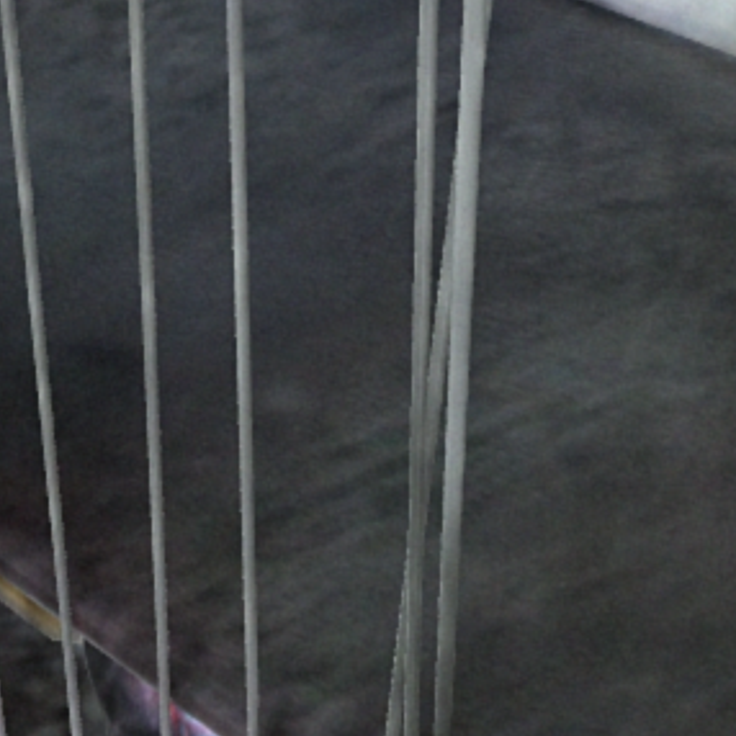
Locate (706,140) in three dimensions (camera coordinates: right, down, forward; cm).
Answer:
(8.3, -5.6, 38.3)

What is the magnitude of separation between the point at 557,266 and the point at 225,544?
11.0cm

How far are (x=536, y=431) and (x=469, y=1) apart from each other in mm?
183

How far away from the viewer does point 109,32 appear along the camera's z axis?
415 mm

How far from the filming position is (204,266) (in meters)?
0.332

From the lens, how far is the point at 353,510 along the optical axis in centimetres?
27.4

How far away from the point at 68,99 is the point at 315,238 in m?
0.086

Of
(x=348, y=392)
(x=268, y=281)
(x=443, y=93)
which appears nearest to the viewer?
(x=348, y=392)

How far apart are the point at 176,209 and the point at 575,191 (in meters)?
0.093

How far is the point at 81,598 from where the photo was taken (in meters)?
0.255

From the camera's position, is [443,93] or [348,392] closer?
[348,392]

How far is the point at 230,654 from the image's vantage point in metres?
0.247

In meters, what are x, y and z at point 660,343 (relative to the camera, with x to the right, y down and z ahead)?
(0.060, -0.005, 0.317)

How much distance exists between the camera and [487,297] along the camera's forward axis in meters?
0.327

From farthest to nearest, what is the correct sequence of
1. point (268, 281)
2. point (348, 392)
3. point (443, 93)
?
point (443, 93) > point (268, 281) > point (348, 392)

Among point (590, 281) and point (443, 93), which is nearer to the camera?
point (590, 281)

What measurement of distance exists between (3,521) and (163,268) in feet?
0.264

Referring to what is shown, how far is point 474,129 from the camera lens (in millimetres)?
122

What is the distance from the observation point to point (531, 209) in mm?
355

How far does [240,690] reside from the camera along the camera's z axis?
0.241m

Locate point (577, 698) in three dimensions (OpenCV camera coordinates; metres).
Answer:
(0.033, 0.052, 0.242)
